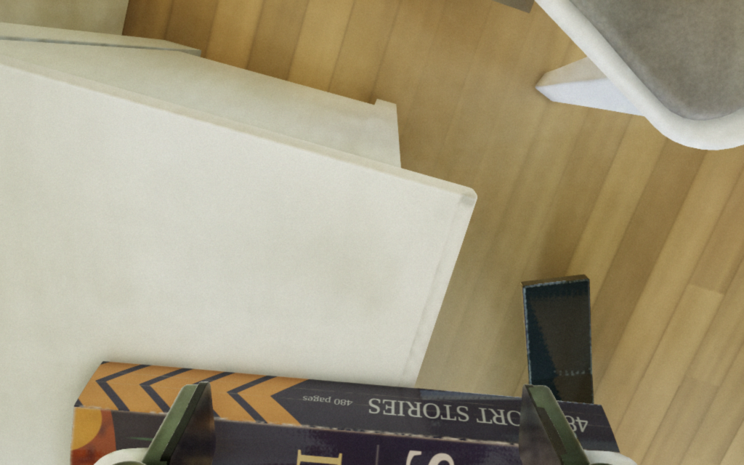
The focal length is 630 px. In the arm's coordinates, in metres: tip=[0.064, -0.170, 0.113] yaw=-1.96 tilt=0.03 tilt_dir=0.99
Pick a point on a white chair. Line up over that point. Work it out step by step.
White chair: pixel (610, 73)
Going straight down, the gripper lands at: (372, 326)
Error right in the image ~ 0.133 m
Error up in the image ~ 0.088 m
Image right, in the arm's axes = (cos(yaw), sin(yaw)) = (cos(-1.96), sin(-1.96)) = (-0.379, -0.925)
Image up, in the arm's axes = (-sin(yaw), cos(yaw)) = (0.925, -0.379)
Move = error right * image right + error up * image up = 0.133 * (-0.379, -0.925) + 0.088 * (0.925, -0.379) = (0.031, -0.156) m
New position = tip + move = (0.064, -0.170) + (0.031, -0.156) = (0.095, -0.326) m
Length of the move = sqrt(0.031**2 + (-0.156)**2) = 0.159 m
Lined up already (within 0.02 m)? 0.159 >= 0.02, so no
